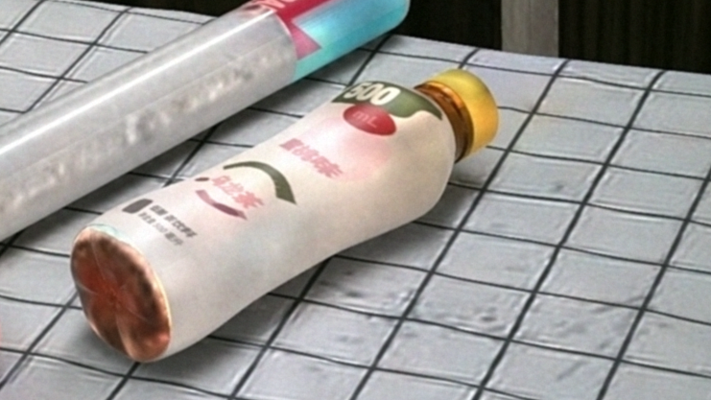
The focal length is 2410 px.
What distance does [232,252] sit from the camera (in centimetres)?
99.9

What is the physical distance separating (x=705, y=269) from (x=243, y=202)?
0.697 feet

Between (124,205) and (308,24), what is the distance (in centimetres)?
23.2

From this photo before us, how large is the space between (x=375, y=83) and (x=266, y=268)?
11.6cm

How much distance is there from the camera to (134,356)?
1.003 metres

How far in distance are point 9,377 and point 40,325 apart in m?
0.040

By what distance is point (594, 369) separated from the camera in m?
1.008

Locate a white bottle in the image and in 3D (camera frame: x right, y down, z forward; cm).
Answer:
(140, 291), at (-8.7, 3.7, 97.8)

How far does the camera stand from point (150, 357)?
997mm

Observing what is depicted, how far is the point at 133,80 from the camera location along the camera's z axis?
3.723 feet

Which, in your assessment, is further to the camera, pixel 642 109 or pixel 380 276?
pixel 642 109

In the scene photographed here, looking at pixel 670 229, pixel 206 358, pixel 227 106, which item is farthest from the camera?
pixel 227 106

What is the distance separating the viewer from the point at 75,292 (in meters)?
1.060

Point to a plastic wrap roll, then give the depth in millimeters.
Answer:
[174, 85], 1143 millimeters

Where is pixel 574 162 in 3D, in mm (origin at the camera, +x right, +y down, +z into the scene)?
(104, -18, 1154)

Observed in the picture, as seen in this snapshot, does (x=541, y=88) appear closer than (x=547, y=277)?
No

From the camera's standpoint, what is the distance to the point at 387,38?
49.88 inches

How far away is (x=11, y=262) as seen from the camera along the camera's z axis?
1.083m

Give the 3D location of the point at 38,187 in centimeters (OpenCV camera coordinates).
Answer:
(-14.3, -0.6, 108.5)
